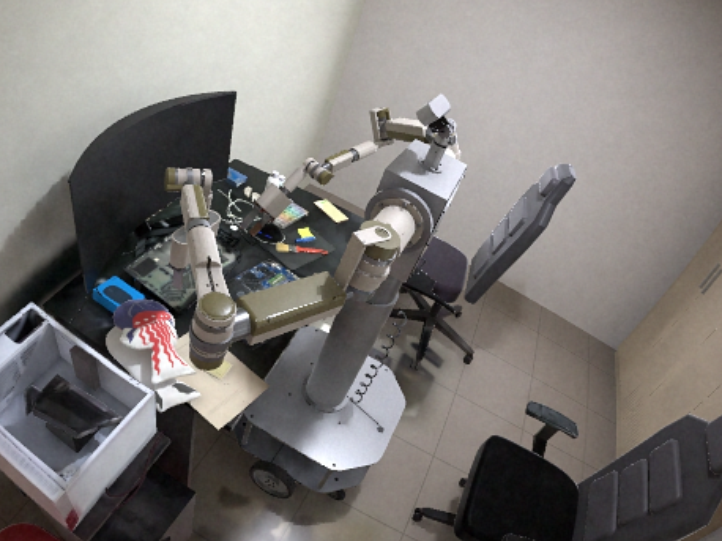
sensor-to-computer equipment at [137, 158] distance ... 1.3 m.
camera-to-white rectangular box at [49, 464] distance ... 1.0 m.
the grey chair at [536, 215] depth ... 2.1 m.
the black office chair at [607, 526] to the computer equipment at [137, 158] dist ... 2.0 m.
